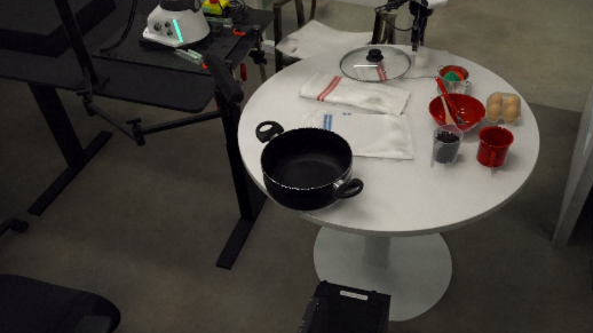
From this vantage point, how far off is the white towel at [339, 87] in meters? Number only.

1.81

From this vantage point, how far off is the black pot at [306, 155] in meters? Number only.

1.56

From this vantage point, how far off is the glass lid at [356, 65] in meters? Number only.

1.86

